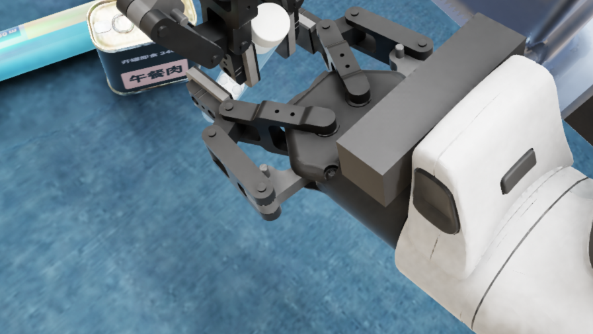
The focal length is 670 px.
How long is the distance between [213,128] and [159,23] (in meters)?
0.096

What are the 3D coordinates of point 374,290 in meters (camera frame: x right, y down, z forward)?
(0.073, 0.115, 0.628)

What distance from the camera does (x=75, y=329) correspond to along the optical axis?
0.591 meters

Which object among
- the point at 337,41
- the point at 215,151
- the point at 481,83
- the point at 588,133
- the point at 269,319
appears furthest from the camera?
the point at 588,133

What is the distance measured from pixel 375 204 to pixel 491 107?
85 millimetres

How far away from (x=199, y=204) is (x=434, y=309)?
0.242 meters

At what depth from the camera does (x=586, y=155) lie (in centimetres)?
69.5

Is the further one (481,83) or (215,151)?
(215,151)

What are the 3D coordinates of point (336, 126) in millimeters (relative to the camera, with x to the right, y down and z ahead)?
(21, -21, 353)

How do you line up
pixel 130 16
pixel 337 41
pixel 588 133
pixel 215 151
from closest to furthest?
pixel 130 16
pixel 215 151
pixel 337 41
pixel 588 133

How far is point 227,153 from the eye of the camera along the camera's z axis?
1.169 feet

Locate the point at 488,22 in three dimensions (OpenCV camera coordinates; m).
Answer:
(0.083, -0.063, 0.291)

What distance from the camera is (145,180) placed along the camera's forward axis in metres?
0.641

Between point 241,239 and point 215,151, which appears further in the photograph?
point 241,239

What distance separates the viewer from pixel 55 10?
0.692 meters

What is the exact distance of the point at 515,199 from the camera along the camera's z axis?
27.8cm

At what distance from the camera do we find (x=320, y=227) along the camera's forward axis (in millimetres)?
643

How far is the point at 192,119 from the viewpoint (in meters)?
0.666

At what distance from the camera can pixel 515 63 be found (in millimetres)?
266

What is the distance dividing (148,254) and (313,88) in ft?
1.023

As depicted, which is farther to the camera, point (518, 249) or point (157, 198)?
point (157, 198)

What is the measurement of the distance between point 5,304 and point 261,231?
23.8 cm

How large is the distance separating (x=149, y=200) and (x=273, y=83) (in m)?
0.174
